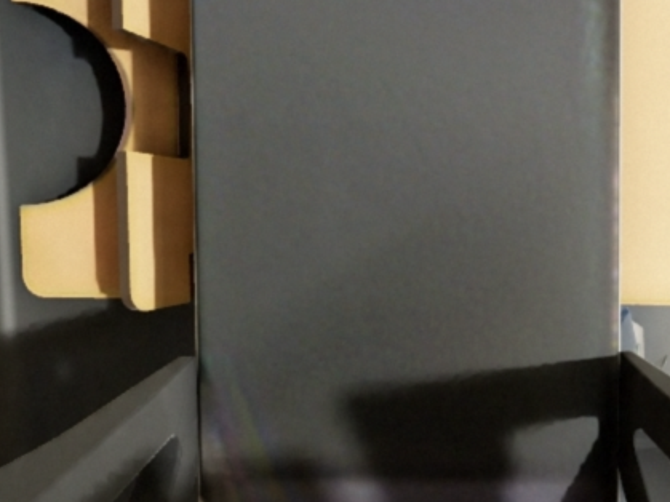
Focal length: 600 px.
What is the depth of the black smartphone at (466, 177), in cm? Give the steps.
Physical size ≈ 7.7 cm
Edges: (193, 177), (620, 177)
Apparent size = 620 − 193 = 427 px
Distance = focal length × physical size / apparent size = 600 × 7.7 / 427 = 10.8 cm
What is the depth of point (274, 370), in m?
0.111
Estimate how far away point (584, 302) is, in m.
0.111
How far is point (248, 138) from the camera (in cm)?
10.8
